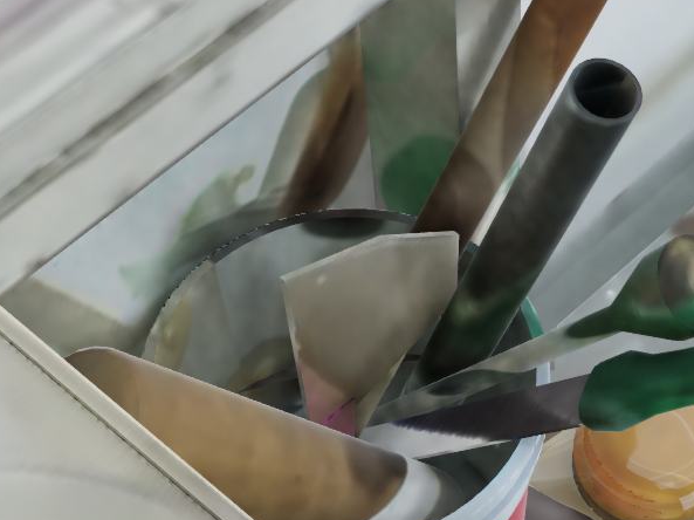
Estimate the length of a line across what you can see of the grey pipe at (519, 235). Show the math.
Real size ≈ 2.9 cm
Opposite edges: (491, 221), (552, 253)
Size in pixels = √((552 − 491)² + (253 − 221)²) = 69 px
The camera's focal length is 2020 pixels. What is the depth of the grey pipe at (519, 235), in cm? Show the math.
Distance from the camera = focal length × real size / size in pixels = 2020 × 2.9 / 69 = 84.9 cm
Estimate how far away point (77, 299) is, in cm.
88.7
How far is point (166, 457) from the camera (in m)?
0.49
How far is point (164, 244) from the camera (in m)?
0.91
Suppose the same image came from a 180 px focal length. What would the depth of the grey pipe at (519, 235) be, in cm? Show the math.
Distance from the camera = focal length × real size / size in pixels = 180 × 2.9 / 69 = 7.6 cm
